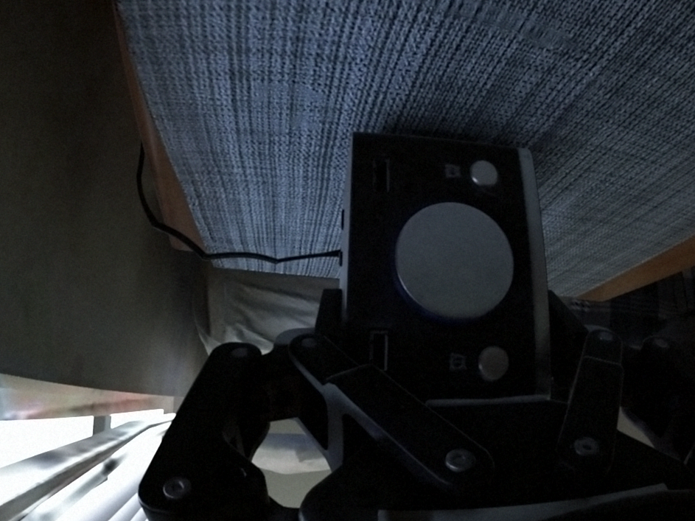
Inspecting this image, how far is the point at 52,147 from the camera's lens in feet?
0.75

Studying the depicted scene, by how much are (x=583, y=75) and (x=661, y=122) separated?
0.167 feet

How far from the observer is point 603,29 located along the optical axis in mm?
108

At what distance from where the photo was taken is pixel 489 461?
68 millimetres

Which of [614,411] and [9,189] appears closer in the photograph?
[614,411]

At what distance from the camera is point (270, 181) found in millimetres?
210

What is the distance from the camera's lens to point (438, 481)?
66 mm

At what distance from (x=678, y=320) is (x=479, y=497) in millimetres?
523

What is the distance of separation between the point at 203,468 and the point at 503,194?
126 millimetres

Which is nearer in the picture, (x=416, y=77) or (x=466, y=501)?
(x=466, y=501)

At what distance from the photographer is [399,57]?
0.429 ft

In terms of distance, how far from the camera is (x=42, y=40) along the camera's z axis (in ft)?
0.58

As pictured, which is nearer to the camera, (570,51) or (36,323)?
(570,51)

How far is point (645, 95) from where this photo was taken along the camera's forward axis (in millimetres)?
131

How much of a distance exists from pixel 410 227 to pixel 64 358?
0.30m

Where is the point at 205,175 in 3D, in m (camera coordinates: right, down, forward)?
(-0.070, -0.042, 0.204)

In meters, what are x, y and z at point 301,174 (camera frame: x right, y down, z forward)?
(-0.022, -0.041, 0.203)
